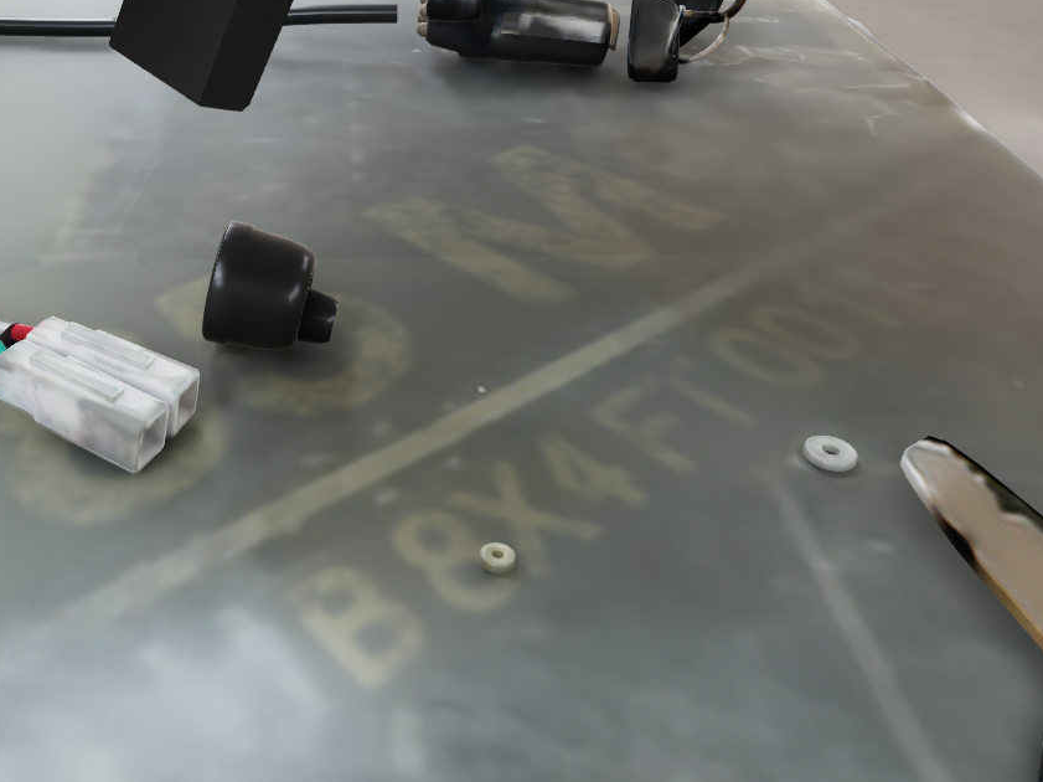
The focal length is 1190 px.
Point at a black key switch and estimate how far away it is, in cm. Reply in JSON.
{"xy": [537, 24], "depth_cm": 30.7}
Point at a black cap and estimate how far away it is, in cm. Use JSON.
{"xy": [242, 298], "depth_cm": 17.9}
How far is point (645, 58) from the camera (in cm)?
31.1
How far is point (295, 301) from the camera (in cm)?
18.0
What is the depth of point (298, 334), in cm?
18.8
